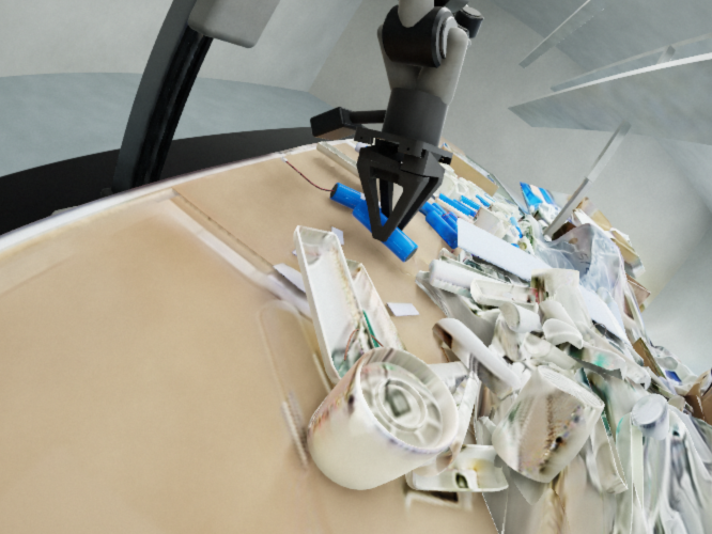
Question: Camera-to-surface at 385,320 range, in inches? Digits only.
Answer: 10.2

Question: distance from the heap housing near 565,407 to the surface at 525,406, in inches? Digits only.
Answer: 0.9

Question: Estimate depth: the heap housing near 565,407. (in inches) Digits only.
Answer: 6.0

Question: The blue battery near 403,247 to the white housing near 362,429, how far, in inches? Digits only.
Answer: 9.0

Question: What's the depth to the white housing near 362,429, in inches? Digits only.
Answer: 5.0

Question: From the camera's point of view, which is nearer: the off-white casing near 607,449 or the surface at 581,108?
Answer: off-white casing near 607,449

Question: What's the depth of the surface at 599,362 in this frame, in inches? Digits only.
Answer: 7.8

